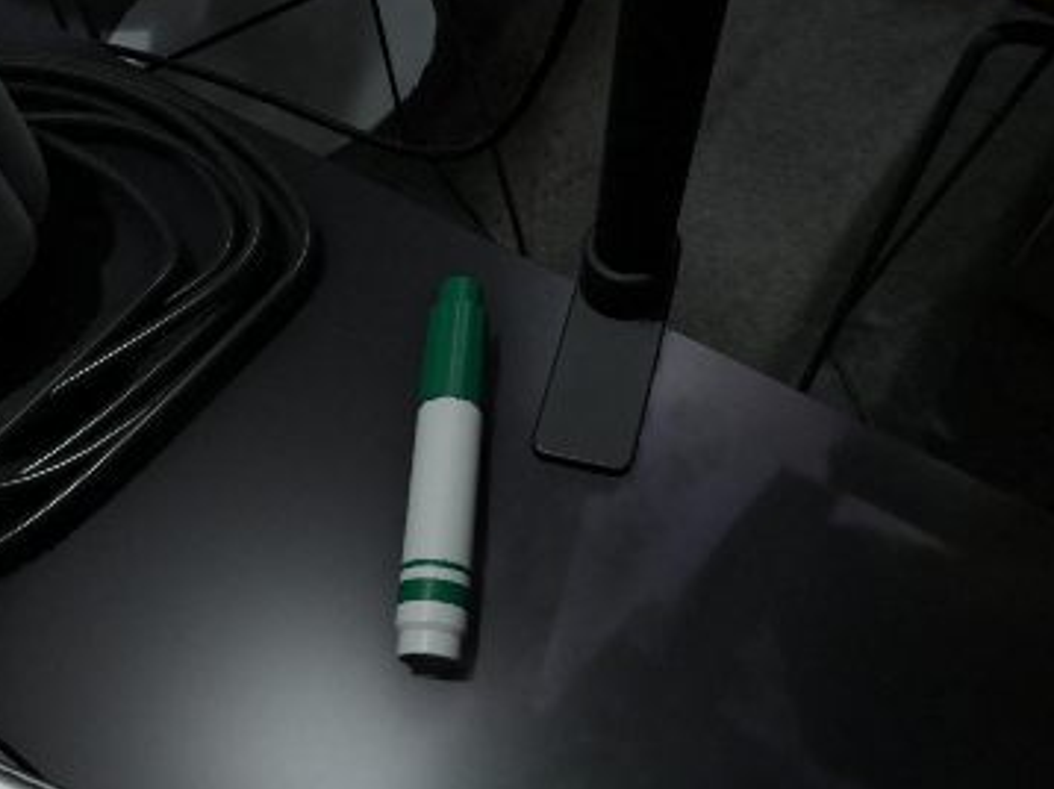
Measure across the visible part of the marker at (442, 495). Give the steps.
Actual size ≈ 7.3 cm
Edges: (427, 667), (452, 397)
Size in pixels = √((452 - 427)² + (667 - 397)²) = 271 px
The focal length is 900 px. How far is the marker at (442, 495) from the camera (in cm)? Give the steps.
Depth = focal length × actual size / size in pixels = 900 × 7.3 / 271 = 24.2 cm
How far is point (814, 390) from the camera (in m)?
1.17
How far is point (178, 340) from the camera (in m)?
0.29
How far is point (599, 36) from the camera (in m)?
1.50
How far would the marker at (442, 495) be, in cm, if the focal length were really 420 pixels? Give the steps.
Depth = focal length × actual size / size in pixels = 420 × 7.3 / 271 = 11.3 cm
